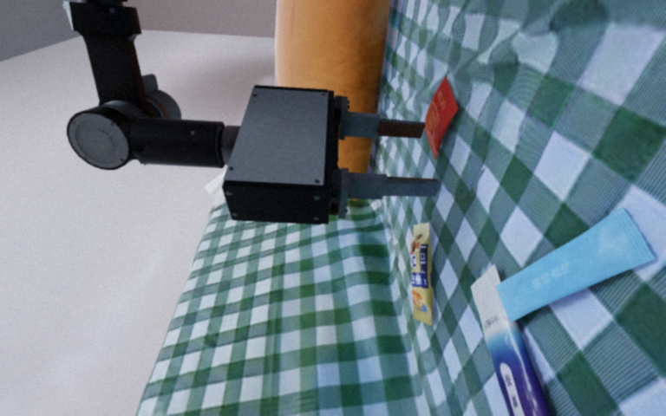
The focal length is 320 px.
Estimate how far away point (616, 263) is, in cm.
14.7
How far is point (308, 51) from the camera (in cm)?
62.2
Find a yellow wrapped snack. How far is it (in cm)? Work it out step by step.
Location: (421, 300)
Endpoints: (419, 222), (423, 322)
Size in pixels = √((423 - 419)² + (322 - 222)²) = 100 px
Physical size ≈ 11.4 cm
Distance from the camera = focal length · physical size / size in pixels = 320 · 11.4 / 100 = 36.5 cm
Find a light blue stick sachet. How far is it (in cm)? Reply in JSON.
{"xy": [583, 267], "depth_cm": 16.1}
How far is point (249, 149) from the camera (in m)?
0.271
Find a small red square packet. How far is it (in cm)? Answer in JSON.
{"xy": [441, 107], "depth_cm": 33.3}
